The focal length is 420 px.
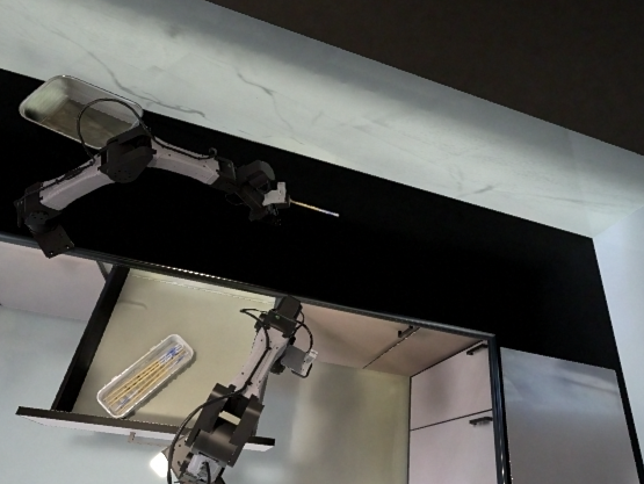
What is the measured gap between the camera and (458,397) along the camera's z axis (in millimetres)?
1611

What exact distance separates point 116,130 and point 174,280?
0.523 meters

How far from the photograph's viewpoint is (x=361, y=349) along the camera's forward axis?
1.808m

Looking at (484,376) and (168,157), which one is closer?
(168,157)

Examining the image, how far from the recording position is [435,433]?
1722 millimetres

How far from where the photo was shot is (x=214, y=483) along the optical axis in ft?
2.961

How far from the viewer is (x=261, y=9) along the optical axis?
848 millimetres

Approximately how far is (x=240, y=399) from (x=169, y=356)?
0.689 metres

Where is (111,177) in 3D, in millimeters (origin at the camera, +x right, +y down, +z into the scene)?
(-493, -152, 1060)

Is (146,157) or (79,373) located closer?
(146,157)

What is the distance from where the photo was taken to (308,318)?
156.2 centimetres

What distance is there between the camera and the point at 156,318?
1395 mm

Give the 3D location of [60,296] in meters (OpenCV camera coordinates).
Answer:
(-0.964, 0.208, 1.671)

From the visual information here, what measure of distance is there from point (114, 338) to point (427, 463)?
1310mm

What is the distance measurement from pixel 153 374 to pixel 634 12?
1.460 meters

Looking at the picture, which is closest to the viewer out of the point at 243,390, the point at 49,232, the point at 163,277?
the point at 243,390

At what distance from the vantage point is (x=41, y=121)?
4.639 feet
